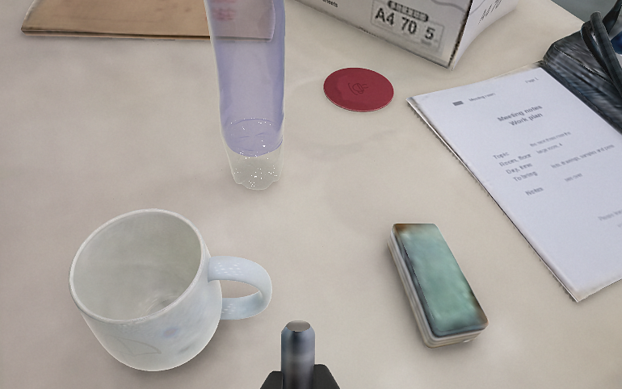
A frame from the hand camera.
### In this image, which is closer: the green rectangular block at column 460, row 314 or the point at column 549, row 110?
the green rectangular block at column 460, row 314

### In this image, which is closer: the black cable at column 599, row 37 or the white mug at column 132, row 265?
the white mug

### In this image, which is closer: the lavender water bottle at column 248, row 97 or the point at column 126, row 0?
the lavender water bottle at column 248, row 97

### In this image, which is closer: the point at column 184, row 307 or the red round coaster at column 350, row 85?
the point at column 184, row 307

